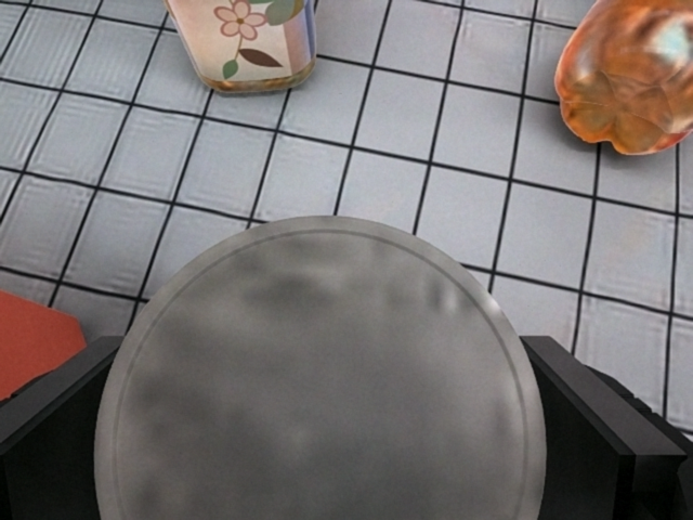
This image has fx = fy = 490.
1. Estimate the true distance between point (232,306) and point (127,343). In m, please.
0.015
2. Camera-to-point (275,300) range? In m, please.
0.069
3. what depth is point (522,471) at
In m, please.
0.062
4. does the camera sit more than 0.04 m from point (418,407)
yes
5. Tell me how far into the scene point (232,306) sits, measured from the camera. In m, please.
0.068
6. Please report the distance between the lens and point (127,343). In m, please.
0.066
7. Checking: how far is point (86,515) from my camera right now? In m, please.
0.063
